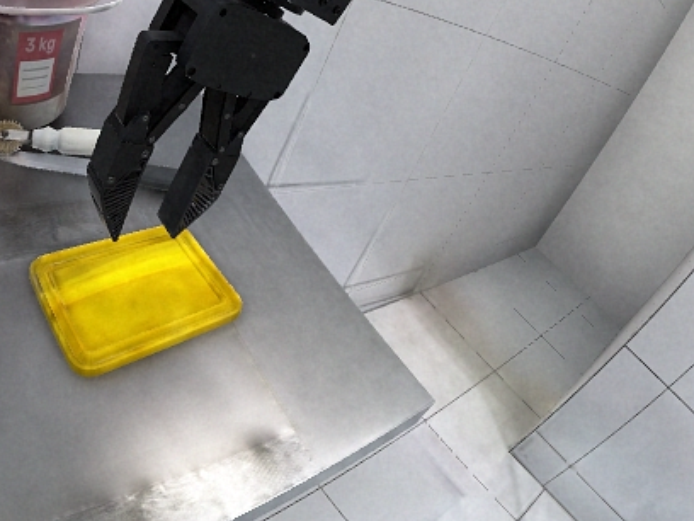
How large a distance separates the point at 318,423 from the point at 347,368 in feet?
0.211

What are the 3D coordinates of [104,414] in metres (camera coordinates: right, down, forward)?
(-0.165, 0.104, 0.295)

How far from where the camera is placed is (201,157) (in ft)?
1.043

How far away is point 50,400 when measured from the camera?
0.282 metres

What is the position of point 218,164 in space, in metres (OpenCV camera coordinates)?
(-0.088, -0.063, 0.321)

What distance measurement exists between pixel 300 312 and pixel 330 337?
0.036 m

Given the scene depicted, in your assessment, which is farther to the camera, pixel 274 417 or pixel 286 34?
pixel 274 417

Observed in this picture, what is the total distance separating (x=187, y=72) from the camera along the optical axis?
0.777 ft

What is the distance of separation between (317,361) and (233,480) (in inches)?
5.20

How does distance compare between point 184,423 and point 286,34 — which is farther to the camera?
point 184,423

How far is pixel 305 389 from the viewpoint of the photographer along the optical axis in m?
0.379

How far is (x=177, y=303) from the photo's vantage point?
0.384 metres

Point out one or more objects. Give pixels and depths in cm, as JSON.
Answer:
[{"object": "white handled pastry wheel", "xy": [77, 142], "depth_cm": 44.6}, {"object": "clear bucket", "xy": [22, 84], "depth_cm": 40.4}]

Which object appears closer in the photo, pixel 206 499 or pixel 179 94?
pixel 179 94

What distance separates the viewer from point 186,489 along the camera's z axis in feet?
0.924

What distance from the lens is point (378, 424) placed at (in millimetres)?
378

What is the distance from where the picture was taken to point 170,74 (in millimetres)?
268

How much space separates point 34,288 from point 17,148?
179mm
